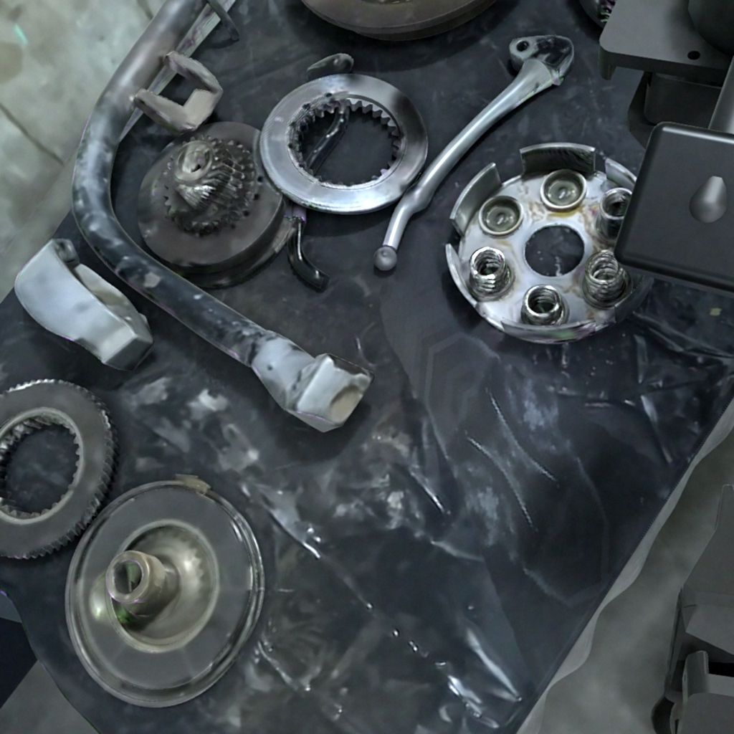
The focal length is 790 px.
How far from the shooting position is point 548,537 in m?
0.381

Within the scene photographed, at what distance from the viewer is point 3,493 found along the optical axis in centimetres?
46.5

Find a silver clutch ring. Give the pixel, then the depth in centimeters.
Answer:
(279, 132), 46.5 centimeters

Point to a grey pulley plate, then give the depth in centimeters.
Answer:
[195,599], 41.7 centimeters

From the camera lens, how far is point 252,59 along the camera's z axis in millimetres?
526

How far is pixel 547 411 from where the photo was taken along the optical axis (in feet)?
1.313

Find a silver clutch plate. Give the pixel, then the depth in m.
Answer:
(584,155), 0.421 m

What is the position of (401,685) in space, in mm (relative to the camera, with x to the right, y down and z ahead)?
(17, 153, 378)

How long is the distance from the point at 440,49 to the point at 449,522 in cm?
29.0

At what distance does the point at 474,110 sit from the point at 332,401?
0.667ft

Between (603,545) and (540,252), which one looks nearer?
(603,545)

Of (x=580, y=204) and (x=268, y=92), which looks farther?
(x=268, y=92)

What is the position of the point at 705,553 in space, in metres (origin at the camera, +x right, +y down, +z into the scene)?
(0.114, 0.063, 0.266)

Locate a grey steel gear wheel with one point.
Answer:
(51, 400)

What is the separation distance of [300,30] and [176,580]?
35.8 centimetres

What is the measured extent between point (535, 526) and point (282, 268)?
208 mm

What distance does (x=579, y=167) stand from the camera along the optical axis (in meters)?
0.431

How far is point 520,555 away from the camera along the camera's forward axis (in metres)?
0.382

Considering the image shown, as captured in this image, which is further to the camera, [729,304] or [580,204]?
[580,204]

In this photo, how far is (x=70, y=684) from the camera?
0.423m

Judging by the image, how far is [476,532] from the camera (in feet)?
1.282
